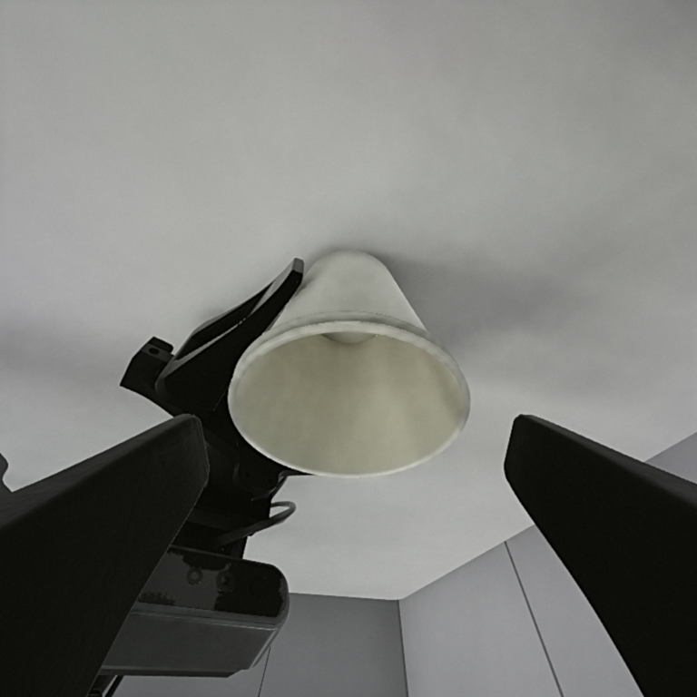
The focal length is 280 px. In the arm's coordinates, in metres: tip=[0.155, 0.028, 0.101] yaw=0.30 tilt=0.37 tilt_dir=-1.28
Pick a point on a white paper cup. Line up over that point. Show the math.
White paper cup: at (286, 386)
Going straight down, the gripper lands at: (353, 307)
Offset right in the image ~ -0.030 m
Offset up in the image ~ -0.016 m
Image right, in the arm's axes = (cos(yaw), sin(yaw)) = (cos(0.30), sin(0.30)) = (0.955, 0.296)
Image up, in the arm's axes = (-sin(yaw), cos(yaw)) = (-0.296, 0.955)
Move = offset right * image right + offset up * image up = -0.030 * (0.955, 0.296) + (-0.016) * (-0.296, 0.955) = (-0.024, -0.024) m
New position = tip + move = (0.155, 0.028) + (-0.024, -0.024) = (0.131, 0.004) m
Distance to move = sqrt((-0.024)**2 + (-0.024)**2) = 0.034 m
Lined up before the move (within 0.02 m)? 0.034 >= 0.02, so no
